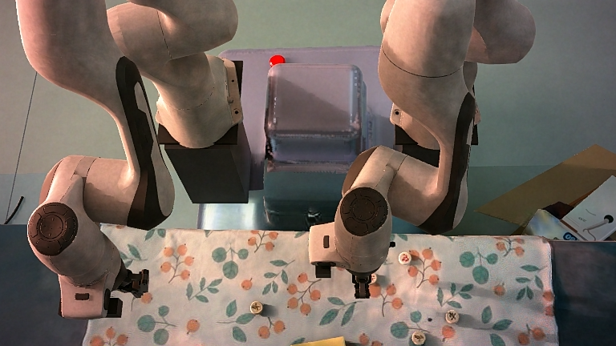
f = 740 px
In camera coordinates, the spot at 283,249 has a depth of 1.44 m.
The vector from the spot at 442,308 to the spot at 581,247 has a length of 0.30 m.
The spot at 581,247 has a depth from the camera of 1.42 m.
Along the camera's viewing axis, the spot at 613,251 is 1.42 m out.
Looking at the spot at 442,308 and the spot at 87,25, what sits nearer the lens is the spot at 87,25.
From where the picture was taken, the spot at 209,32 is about 1.23 m away.
